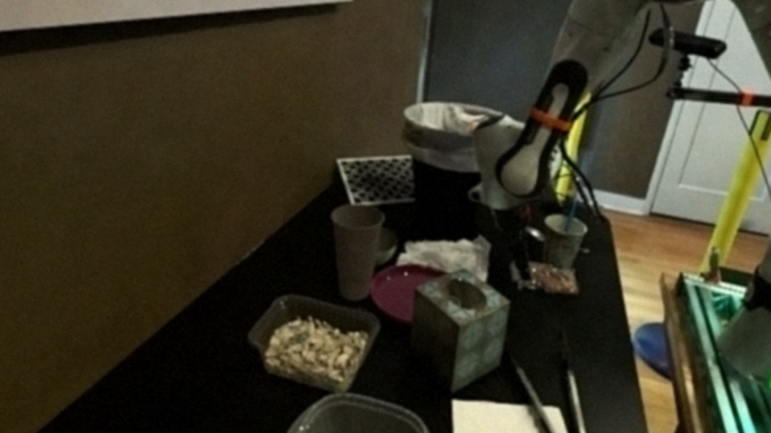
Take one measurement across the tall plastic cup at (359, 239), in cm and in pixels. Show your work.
Real span ≈ 18.4 cm
Endpoints: (356, 204), (366, 296)
Apparent span = √((366 − 356)² + (296 − 204)²) = 93 px
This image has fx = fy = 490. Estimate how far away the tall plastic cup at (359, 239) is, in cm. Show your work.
Distance from the camera = focal length × real span / apparent span = 490 × 18.4 / 93 = 96.9 cm
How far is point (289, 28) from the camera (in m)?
1.078
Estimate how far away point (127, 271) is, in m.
0.759
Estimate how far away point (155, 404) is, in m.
0.703
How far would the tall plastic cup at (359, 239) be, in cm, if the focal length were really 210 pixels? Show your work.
Distance from the camera = focal length × real span / apparent span = 210 × 18.4 / 93 = 41.5 cm
